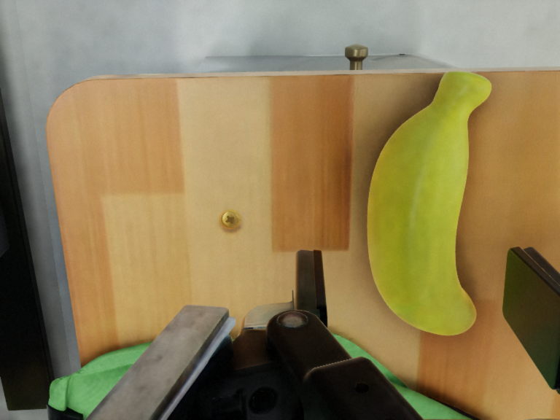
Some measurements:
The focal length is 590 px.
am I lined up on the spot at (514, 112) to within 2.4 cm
No
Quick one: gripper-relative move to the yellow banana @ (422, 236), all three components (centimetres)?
0.8 to the right, 0.2 up and 2.1 forward
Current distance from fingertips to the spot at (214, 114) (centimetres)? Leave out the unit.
8.6
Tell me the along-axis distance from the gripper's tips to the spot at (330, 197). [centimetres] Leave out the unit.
5.1
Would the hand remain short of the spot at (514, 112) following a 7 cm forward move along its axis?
No
